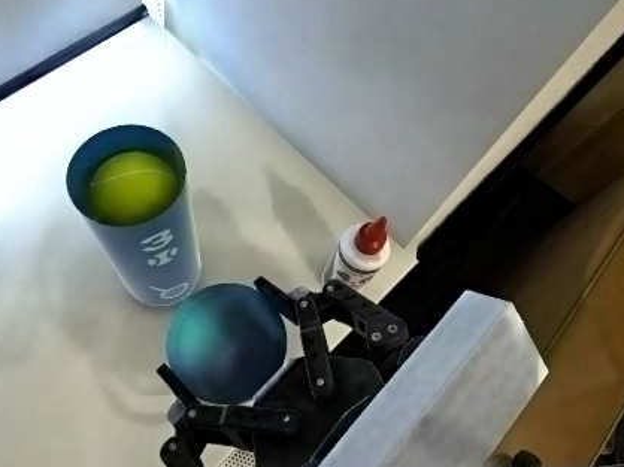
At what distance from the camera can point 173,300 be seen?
0.447 meters

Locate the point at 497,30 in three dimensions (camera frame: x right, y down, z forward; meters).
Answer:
(0.107, -0.120, 0.297)

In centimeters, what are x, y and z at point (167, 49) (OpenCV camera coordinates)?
(-18.6, -23.6, 59.7)

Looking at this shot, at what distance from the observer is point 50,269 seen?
46.7 centimetres

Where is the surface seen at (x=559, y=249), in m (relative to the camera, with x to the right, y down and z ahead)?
(0.426, 0.024, 0.928)

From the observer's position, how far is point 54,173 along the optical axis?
50.7 centimetres

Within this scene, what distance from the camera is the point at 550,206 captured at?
1545mm

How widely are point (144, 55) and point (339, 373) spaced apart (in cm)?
49.0

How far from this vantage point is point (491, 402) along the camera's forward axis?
17.7 centimetres

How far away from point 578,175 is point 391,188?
71.7 centimetres

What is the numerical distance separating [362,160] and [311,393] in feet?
0.886

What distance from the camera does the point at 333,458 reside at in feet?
0.531

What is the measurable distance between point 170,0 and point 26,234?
31.6 centimetres

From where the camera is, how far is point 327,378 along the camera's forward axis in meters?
0.267

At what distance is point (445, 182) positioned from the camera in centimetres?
41.9

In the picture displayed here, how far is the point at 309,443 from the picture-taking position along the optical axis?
0.827 feet

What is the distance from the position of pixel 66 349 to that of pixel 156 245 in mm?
198
